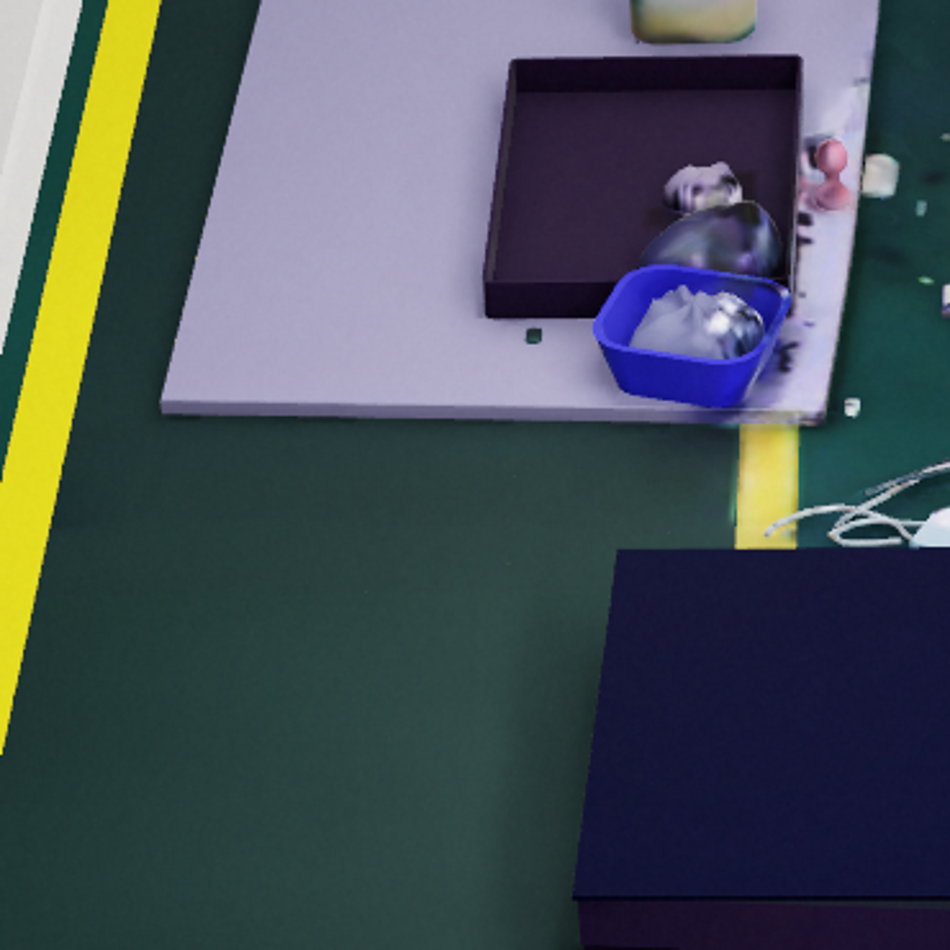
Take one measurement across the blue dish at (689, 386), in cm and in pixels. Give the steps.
Actual size ≈ 11.6 cm
Opposite edges: (593, 321), (772, 348)
Size in pixels = √((772 - 593)² + (348 - 321)²) = 181 px
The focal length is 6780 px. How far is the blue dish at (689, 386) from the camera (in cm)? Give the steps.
Distance from the camera = focal length · actual size / size in pixels = 6780 · 11.6 / 181 = 434.5 cm
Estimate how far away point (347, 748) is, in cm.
395.7
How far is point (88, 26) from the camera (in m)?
4.659
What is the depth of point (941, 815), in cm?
377.4
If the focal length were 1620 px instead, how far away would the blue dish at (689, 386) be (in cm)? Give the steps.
Distance from the camera = focal length · actual size / size in pixels = 1620 · 11.6 / 181 = 103.8 cm
